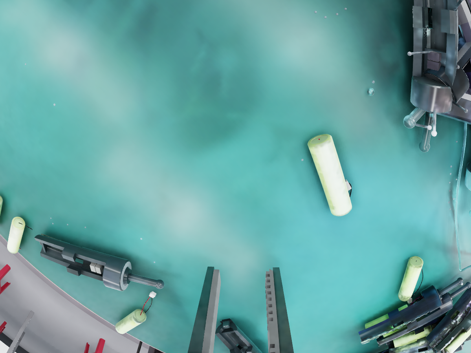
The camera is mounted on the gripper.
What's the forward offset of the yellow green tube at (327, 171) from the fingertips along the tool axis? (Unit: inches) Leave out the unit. 1.2
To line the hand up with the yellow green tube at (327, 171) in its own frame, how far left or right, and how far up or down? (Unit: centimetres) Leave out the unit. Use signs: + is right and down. 4.7, -5.0
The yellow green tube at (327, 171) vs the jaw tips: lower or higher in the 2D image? Higher
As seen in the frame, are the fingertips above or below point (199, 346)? Above
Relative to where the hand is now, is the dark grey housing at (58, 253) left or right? left
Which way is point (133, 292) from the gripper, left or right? left
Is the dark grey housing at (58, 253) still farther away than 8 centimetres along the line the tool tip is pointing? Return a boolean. False
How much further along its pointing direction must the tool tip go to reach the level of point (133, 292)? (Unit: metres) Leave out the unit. 0.042
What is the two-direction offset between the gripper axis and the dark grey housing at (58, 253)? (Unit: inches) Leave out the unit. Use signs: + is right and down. -6.6, 1.2
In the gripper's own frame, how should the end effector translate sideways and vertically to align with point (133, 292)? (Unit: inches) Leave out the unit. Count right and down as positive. -4.2, 3.1
